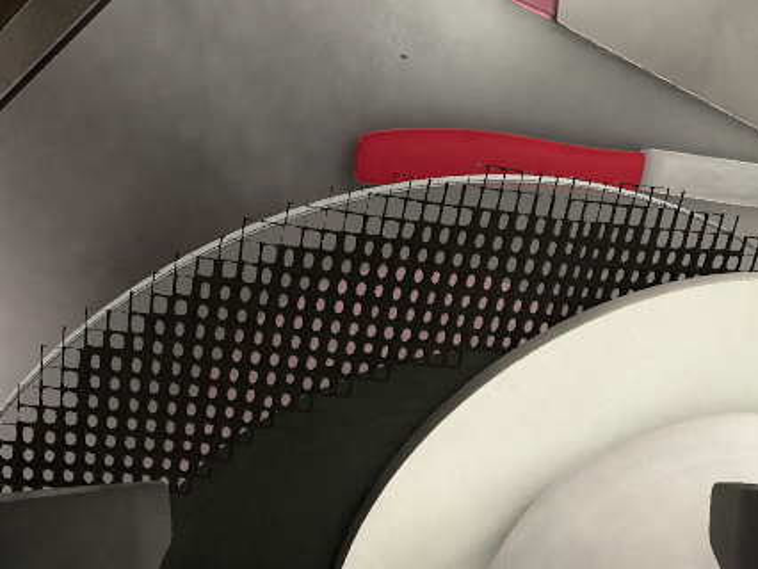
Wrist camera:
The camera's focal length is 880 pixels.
left/right shift for the black mesh disc seen at (363,422) (millimeters; positive means right)	-20
lateral correction for the surface at (43,484) (millimeters; positive means right)	-92
Tool tip up/down in camera frame to the round perforated disc seen at (290,232)	up
